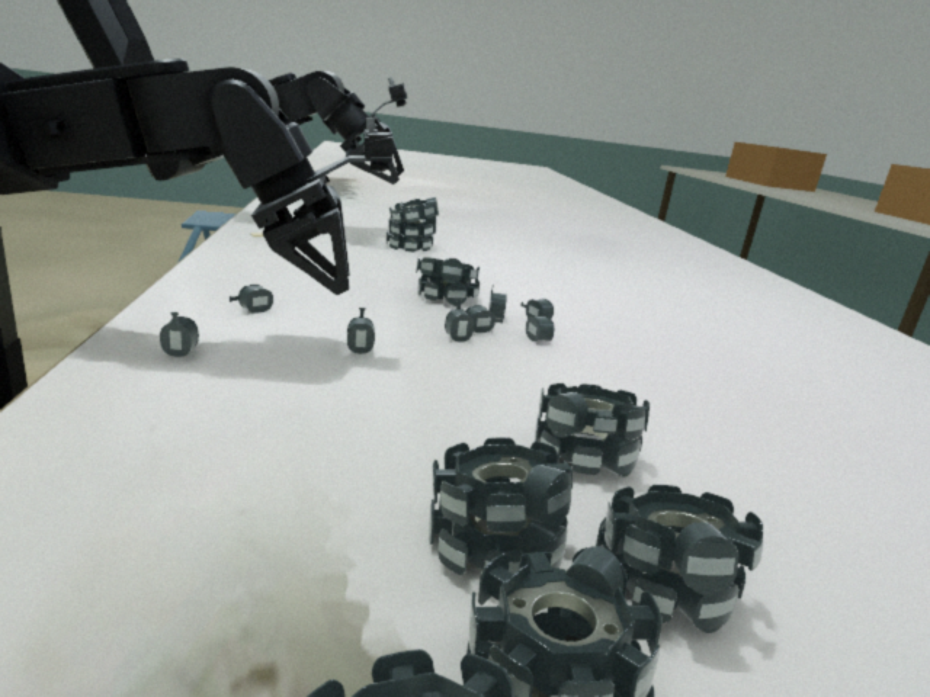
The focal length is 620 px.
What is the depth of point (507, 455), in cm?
40.4
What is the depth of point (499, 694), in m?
0.208
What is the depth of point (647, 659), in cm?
25.3
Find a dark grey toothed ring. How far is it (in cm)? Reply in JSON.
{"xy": [416, 212], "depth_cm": 105.6}
